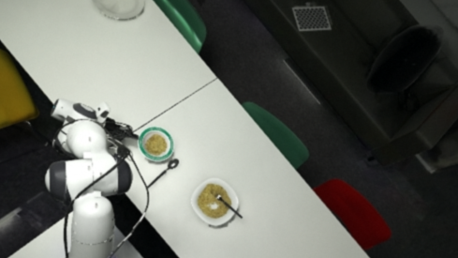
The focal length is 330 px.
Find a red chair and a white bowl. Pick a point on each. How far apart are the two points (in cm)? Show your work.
Red chair: pixel (376, 231), depth ≈ 192.4 cm
White bowl: pixel (145, 137), depth ≈ 155.0 cm
Gap across the image ≈ 130.8 cm
Depth gap = 192.4 - 155.0 = 37.4 cm
Straight-line distance = √(gap across the image² + depth gap²) = √(130.8² + 37.4²) = 136.0 cm
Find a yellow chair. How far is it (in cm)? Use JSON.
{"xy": [1, 89], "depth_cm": 171.4}
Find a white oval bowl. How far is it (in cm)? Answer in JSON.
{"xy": [218, 222], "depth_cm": 155.7}
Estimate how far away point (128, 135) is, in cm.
144.8
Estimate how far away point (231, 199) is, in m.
1.62
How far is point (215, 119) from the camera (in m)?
1.74
